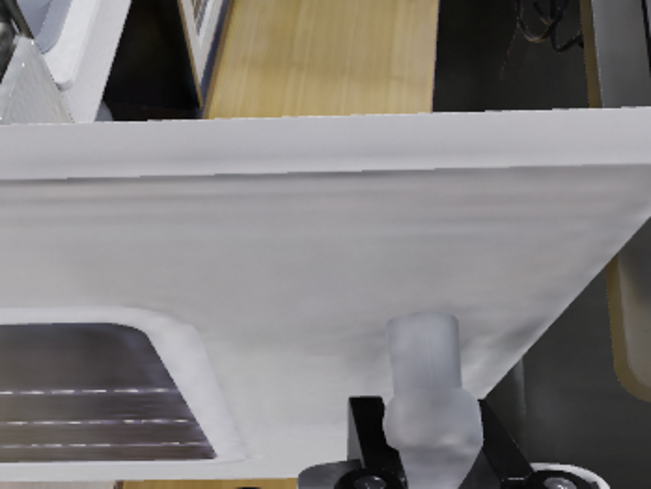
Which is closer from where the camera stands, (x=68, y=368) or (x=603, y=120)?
(x=603, y=120)

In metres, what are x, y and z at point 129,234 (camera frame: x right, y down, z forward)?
(-0.029, -0.002, 0.112)

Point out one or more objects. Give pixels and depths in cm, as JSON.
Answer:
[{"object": "fridge door", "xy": [247, 245], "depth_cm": 11.8}]

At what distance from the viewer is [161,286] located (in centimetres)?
13.2

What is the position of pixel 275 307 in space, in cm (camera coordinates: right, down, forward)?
(-0.9, 1.2, 14.3)

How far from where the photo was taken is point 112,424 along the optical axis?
0.767 ft

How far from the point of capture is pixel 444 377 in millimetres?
144

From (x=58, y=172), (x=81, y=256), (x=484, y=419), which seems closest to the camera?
(x=58, y=172)

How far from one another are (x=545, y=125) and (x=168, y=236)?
5.5 centimetres

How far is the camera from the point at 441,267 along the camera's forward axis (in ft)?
0.422

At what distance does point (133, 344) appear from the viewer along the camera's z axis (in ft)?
0.527

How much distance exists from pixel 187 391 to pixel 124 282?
0.076 m

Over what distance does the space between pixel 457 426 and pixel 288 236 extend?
0.162ft

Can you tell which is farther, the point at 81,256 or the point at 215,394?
the point at 215,394

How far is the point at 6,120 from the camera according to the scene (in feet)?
1.485

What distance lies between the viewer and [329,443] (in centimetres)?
27.1

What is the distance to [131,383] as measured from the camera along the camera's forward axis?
190mm
